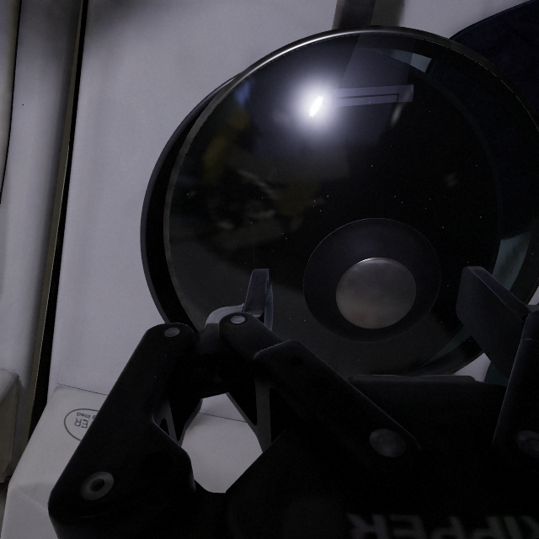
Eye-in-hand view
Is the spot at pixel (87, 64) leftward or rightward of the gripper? left
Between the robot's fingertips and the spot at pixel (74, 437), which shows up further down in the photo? The spot at pixel (74, 437).
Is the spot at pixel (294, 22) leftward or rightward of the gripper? left
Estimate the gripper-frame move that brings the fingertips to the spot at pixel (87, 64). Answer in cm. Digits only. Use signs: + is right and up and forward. (-16.9, 9.1, 14.7)
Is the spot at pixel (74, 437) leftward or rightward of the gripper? left
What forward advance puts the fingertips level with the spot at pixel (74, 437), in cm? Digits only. 9.1
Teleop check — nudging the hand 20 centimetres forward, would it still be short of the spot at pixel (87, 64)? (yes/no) No.
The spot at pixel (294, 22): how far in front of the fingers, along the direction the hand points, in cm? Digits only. 15.6
